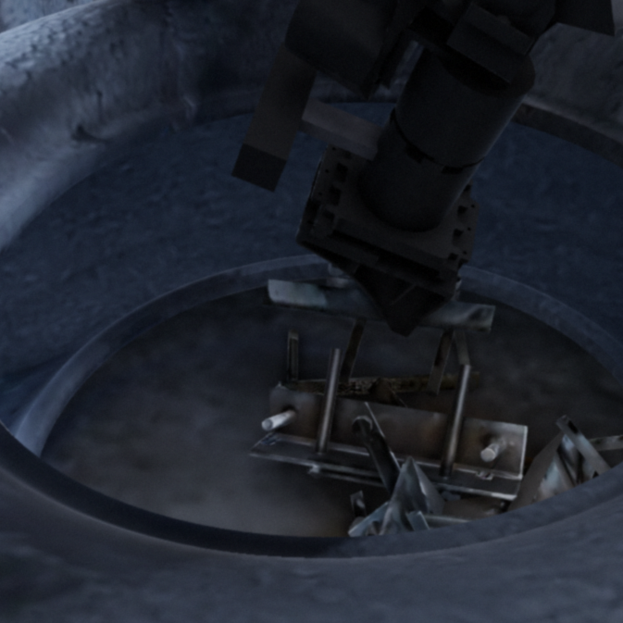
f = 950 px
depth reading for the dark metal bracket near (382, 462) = 54.3cm.
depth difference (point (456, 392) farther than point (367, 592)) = 29.1cm.
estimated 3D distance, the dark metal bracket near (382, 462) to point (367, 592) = 27.1cm.
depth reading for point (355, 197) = 55.7cm.
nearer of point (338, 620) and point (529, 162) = Point (338, 620).
